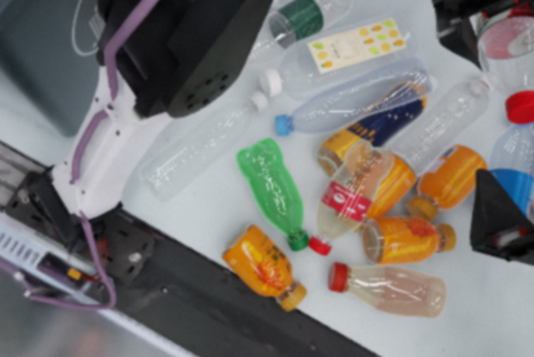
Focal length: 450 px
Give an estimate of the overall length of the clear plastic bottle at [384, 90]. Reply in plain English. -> At full length, the clear plastic bottle at [384, 90] measures close to 20.1 centimeters.
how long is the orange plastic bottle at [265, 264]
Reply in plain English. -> From one end to the other, the orange plastic bottle at [265, 264] is roughly 10.7 centimeters.
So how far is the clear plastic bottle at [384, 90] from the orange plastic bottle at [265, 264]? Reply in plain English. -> distance from the clear plastic bottle at [384, 90] to the orange plastic bottle at [265, 264] is roughly 28.4 centimeters
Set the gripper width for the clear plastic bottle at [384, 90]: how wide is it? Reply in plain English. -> Width-wise, the clear plastic bottle at [384, 90] comes in at 5.9 centimeters.
